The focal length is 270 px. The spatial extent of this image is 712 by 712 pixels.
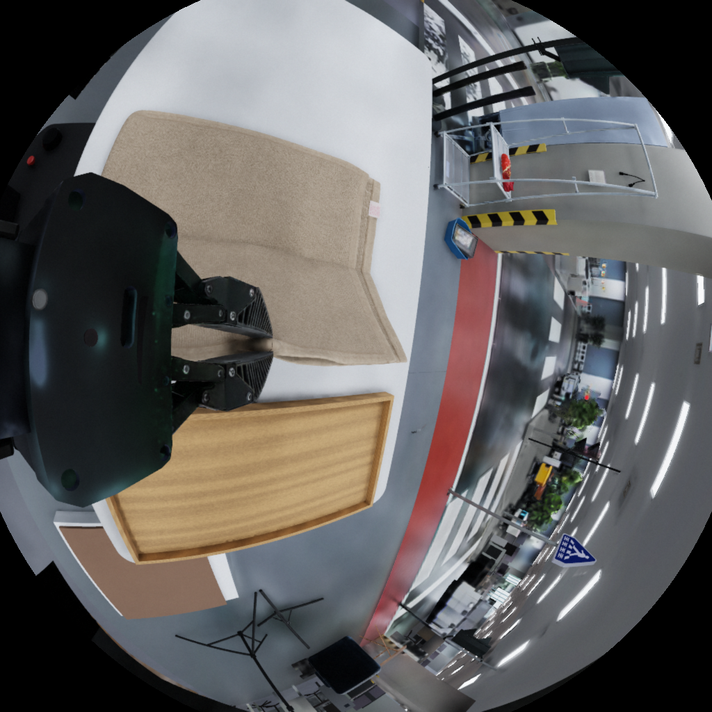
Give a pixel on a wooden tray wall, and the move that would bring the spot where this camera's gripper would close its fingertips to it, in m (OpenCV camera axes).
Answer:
(311, 405), offset (0.006, 0.079, 0.175)

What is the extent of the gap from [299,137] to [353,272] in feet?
0.746

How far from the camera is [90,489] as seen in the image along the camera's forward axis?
1.35 inches

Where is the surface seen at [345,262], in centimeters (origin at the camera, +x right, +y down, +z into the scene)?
(-1.6, -13.8, 37.9)

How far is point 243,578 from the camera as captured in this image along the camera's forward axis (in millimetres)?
1238

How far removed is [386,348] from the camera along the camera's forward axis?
0.336 m

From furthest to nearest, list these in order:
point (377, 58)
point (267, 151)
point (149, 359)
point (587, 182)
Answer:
point (587, 182) > point (377, 58) > point (267, 151) > point (149, 359)

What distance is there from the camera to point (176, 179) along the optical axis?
8.28 inches

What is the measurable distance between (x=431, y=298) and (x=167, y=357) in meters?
1.887

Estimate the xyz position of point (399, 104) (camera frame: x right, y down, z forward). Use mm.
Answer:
(90, -519, 374)

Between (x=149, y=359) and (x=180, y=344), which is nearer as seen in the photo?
(x=149, y=359)

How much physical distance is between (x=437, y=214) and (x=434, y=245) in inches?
9.92

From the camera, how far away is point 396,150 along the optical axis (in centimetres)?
39.8

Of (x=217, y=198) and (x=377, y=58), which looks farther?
(x=377, y=58)

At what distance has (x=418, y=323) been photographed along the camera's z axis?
1769mm

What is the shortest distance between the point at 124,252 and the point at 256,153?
12.59 inches

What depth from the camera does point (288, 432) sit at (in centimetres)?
37.8

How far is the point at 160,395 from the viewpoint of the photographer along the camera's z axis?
64 mm

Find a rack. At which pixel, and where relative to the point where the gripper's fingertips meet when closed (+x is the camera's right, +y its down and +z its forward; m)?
[457, 183], offset (0.769, -1.181, 1.295)
